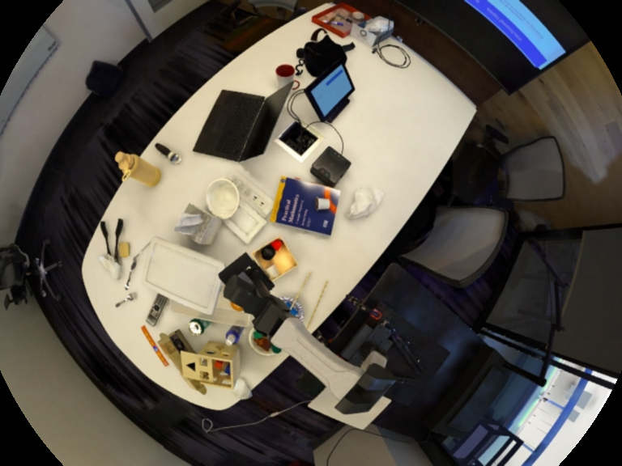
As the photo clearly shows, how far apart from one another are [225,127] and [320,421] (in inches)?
89.73

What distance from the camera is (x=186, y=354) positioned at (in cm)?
73.1

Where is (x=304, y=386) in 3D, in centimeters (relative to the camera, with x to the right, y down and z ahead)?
(-2.3, 57.4, 74.8)

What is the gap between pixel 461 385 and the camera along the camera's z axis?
77.0cm

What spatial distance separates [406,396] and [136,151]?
254.9 cm

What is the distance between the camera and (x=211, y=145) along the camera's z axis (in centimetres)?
90.1

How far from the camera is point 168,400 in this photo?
1.482 metres

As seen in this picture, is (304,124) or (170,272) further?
(304,124)

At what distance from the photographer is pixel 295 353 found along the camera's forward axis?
0.397 metres

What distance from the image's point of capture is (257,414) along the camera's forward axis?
5.107ft

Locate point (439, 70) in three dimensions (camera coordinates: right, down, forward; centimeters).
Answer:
(79.7, -100.9, 105.6)

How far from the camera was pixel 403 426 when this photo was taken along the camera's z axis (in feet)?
2.539

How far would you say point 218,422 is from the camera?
151.5 centimetres

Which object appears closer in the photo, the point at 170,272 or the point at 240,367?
the point at 170,272

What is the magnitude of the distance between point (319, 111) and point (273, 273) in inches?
26.35

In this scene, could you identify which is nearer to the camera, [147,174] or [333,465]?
[147,174]

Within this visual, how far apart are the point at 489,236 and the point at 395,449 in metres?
1.497
